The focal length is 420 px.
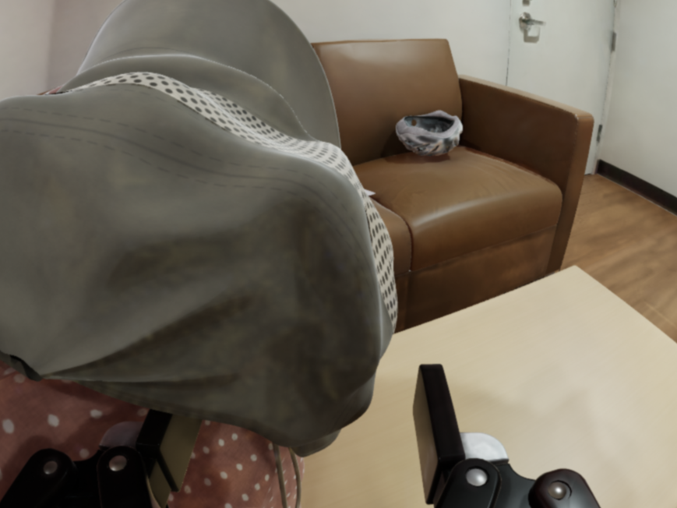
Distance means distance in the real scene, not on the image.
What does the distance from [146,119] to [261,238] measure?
31mm

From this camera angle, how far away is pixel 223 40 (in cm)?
13.7

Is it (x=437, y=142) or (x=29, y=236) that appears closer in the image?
(x=29, y=236)

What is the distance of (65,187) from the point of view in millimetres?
58

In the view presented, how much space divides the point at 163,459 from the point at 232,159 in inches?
2.96

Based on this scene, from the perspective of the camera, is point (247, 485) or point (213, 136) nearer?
point (213, 136)

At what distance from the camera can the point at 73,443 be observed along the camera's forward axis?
11.3 centimetres

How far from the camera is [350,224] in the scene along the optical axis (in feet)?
0.272

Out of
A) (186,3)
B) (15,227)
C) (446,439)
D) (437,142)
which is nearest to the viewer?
(15,227)

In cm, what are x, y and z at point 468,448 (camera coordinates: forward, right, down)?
(9.2, 3.2, 4.8)

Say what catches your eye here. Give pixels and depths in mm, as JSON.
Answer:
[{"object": "grey hat", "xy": [149, 186], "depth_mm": 65}]

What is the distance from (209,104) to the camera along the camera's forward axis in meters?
0.085

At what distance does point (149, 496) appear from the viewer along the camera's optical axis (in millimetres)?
72

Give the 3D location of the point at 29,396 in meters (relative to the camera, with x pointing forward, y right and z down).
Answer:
(0.101, -0.098, 0.045)

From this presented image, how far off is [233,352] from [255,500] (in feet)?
0.566

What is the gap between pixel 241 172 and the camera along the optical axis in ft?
0.245

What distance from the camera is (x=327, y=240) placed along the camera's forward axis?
8.1 cm

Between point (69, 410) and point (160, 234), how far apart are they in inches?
3.77
